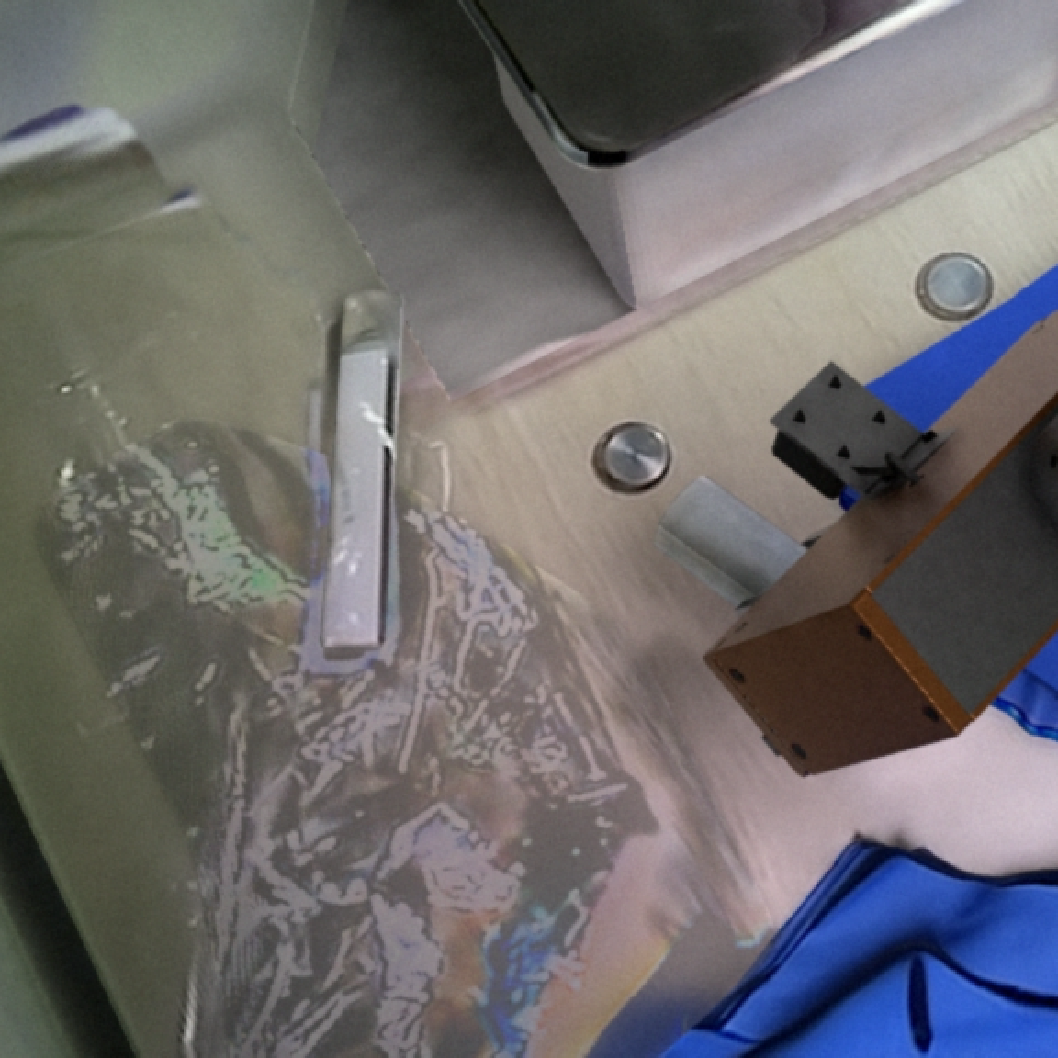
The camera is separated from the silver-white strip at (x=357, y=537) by 104 centimetres.
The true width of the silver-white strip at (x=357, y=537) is 2 centimetres.
